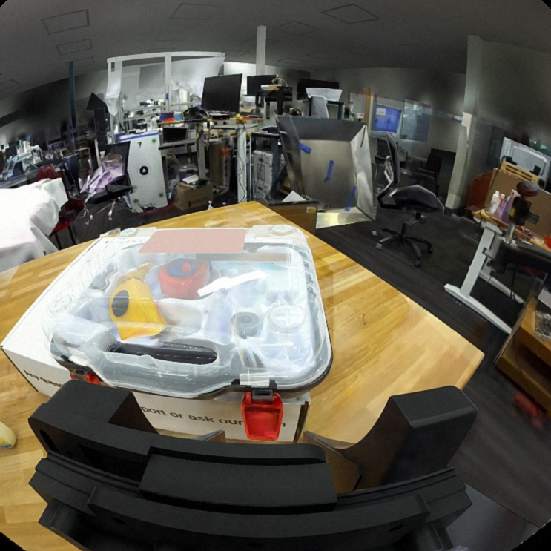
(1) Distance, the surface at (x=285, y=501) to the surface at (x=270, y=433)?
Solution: About 19.2 centimetres.
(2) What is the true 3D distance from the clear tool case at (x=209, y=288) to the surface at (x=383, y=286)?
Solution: About 44.9 centimetres.
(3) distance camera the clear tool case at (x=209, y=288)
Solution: About 22.0 centimetres.
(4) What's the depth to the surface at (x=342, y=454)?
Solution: About 7.2 centimetres.
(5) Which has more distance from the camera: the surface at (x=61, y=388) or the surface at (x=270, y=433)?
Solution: The surface at (x=270, y=433).
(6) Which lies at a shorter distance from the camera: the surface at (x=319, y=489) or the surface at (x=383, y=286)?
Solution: The surface at (x=319, y=489).
